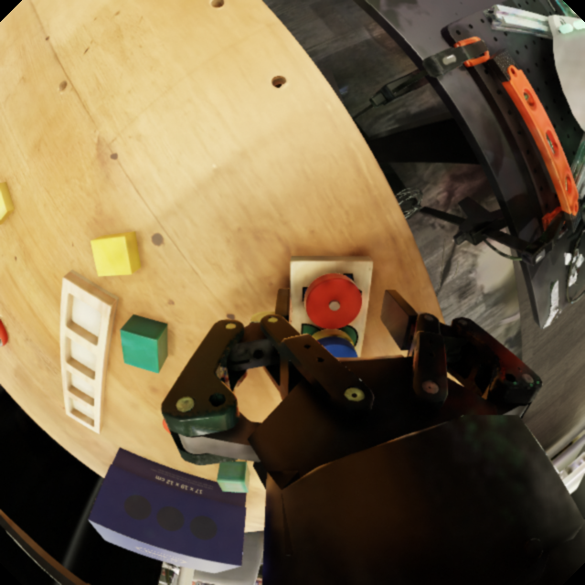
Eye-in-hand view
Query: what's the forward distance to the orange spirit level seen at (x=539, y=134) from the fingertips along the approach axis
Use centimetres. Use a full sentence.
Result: Measured along the approach axis, the fingertips are short of the orange spirit level seen at (x=539, y=134) by 5.7 centimetres.
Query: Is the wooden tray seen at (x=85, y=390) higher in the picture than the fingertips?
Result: No.
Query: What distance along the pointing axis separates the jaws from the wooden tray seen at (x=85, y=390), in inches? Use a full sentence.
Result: To be level with the wooden tray seen at (x=85, y=390), the gripper must still advance 0.7 inches.
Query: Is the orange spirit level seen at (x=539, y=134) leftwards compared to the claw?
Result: No
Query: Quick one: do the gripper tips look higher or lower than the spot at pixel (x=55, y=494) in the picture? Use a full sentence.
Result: The gripper tips are higher in the picture.
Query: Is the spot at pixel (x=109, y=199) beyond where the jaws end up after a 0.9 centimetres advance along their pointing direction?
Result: Yes
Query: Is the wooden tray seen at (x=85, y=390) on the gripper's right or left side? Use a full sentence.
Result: The wooden tray seen at (x=85, y=390) lies to the gripper's left.
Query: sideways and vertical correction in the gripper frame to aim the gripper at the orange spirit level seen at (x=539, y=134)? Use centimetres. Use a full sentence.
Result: To center the orange spirit level seen at (x=539, y=134) on the tool axis, the gripper moves 22.8 centimetres right and 15.3 centimetres up.
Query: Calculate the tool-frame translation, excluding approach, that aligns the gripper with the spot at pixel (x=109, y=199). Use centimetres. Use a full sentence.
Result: Aligning the claw with the spot at pixel (x=109, y=199) in the gripper frame takes 15.8 centimetres left and 6.9 centimetres up.
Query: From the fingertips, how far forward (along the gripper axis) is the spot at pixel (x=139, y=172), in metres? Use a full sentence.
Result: Moving straight along its axis, the tool tip reaches the level of the spot at pixel (x=139, y=172) after 0.019 metres.
